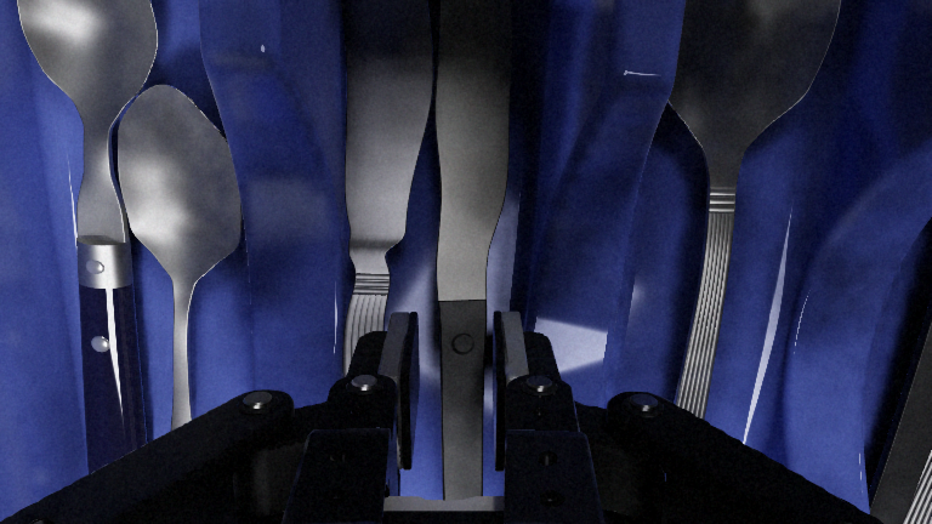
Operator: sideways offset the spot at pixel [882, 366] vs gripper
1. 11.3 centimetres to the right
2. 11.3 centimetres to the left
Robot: 1
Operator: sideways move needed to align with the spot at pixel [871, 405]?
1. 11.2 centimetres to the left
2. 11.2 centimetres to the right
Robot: 2
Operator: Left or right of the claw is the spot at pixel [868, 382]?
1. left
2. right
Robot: 2
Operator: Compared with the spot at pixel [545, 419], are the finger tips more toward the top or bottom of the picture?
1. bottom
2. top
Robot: 2
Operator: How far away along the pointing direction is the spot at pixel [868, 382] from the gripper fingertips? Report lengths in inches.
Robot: 0.2 inches.
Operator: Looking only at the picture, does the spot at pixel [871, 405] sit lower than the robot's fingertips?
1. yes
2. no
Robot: 1
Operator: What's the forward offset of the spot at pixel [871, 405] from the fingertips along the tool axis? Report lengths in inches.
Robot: 0.2 inches.
